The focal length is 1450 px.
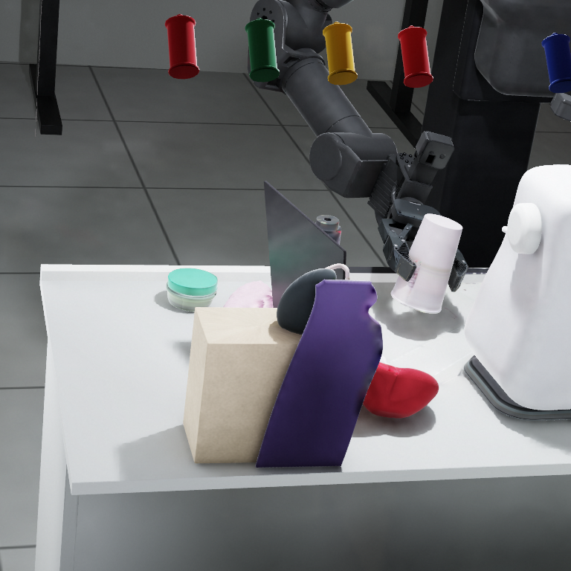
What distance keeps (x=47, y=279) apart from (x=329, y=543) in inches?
21.87

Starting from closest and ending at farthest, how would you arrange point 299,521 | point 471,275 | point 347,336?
1. point 347,336
2. point 299,521
3. point 471,275

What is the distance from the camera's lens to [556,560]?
1.864m

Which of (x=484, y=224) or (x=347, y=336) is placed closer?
(x=347, y=336)

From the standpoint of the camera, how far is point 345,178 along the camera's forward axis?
2.153 meters

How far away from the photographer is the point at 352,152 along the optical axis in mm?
2141

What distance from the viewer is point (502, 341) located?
70.49 inches

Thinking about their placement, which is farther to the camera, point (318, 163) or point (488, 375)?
point (318, 163)

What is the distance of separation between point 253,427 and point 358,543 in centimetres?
25.1

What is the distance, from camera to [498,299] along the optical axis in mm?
1814

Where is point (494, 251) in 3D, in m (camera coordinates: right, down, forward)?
(0.369, -0.060, 2.557)

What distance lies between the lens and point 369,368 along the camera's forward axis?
1613mm

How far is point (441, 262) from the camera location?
1.946m

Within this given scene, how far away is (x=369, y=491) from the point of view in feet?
5.739

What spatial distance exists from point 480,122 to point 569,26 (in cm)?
27.9

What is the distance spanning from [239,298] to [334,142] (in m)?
0.334

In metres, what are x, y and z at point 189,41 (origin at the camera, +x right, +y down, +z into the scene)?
(-0.092, -0.234, 1.387)
